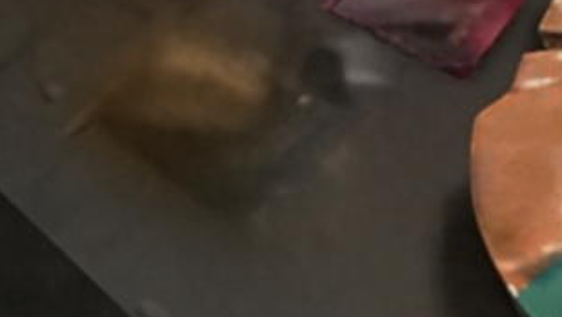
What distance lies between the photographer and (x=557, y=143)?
1754 mm

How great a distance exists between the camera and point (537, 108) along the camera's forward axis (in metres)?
1.78

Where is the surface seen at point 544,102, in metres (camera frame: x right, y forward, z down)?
(0.180, 1.784, -0.038)

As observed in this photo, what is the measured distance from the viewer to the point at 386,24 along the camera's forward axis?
6.629ft

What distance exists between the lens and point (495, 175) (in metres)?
1.77

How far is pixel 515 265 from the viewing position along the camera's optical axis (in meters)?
1.73

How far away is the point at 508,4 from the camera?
6.506 ft

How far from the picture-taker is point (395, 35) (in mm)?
2016

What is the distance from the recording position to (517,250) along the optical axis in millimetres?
1732

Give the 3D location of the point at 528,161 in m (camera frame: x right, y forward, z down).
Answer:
(0.167, 1.761, 0.002)

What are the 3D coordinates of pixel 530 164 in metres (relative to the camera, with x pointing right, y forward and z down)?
(0.168, 1.758, 0.004)

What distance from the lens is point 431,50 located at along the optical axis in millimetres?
1993
